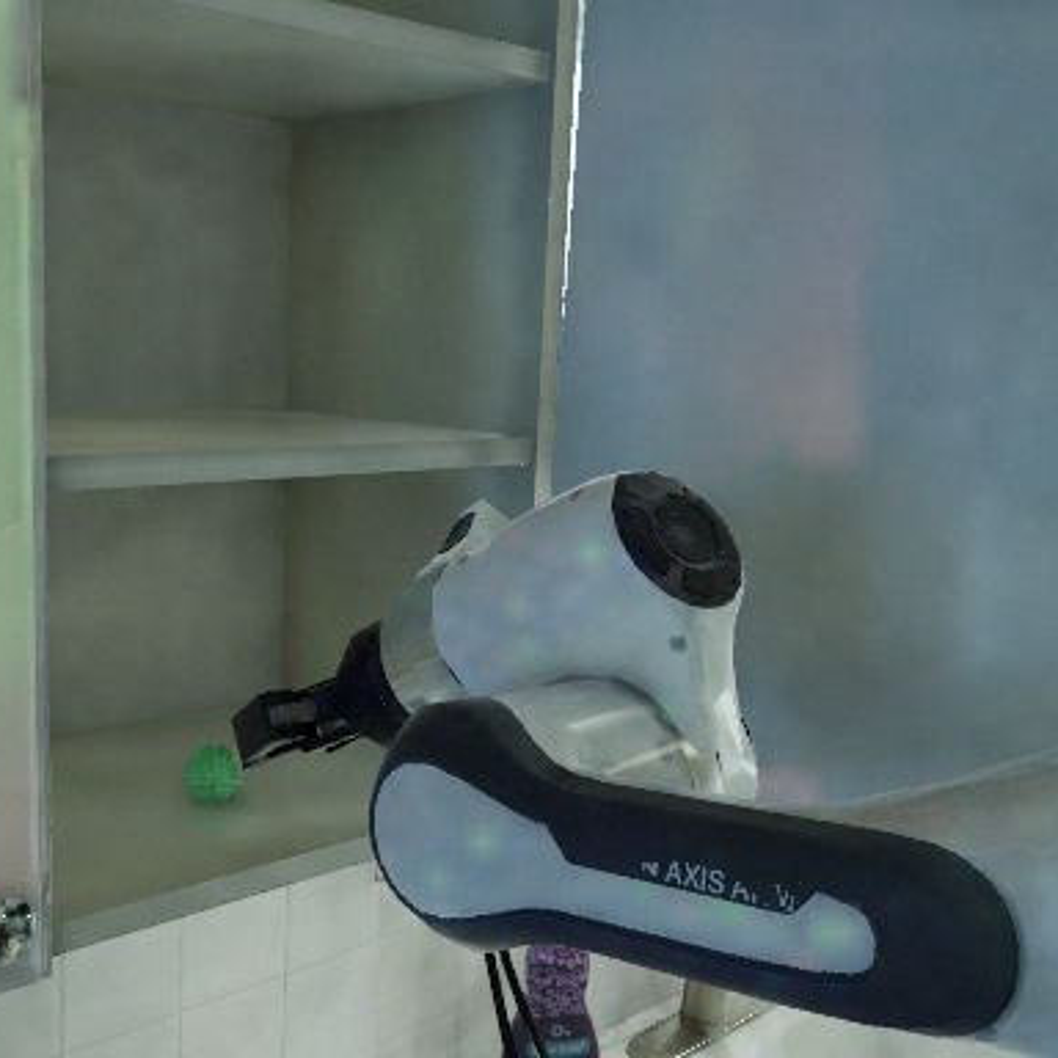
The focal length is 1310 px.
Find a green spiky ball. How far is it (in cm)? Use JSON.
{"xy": [210, 778], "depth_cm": 88.5}
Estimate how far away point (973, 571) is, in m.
0.66
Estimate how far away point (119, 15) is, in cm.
71.1
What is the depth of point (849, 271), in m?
0.70
